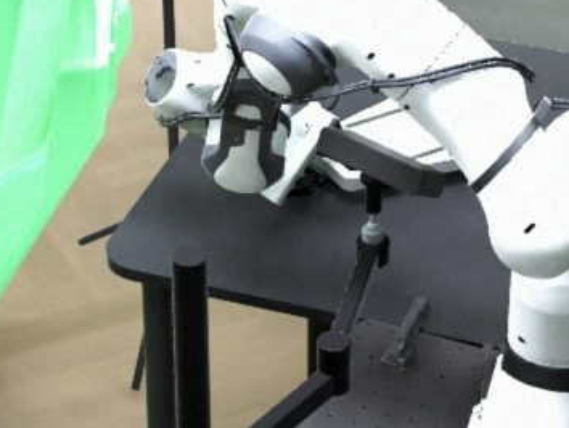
Of the spot at pixel (483, 12) and the spot at pixel (325, 251), nearest the camera position is the spot at pixel (325, 251).
The range from the camera to the spot at pixel (158, 253) is 3.42m.
The spot at pixel (158, 253) lies at a distance from the spot at pixel (487, 329) of about 0.44m.
The real-world distance between the spot at pixel (325, 251) and the spot at pixel (293, 119) is approximately 0.18m.
The z-distance from the camera to the spot at pixel (293, 119) is 3.37m.
As the crow flies, the spot at pixel (483, 12) to the spot at pixel (335, 301) is 0.95m.
From where the picture was taken, the spot at pixel (335, 301) is about 3.33m away.
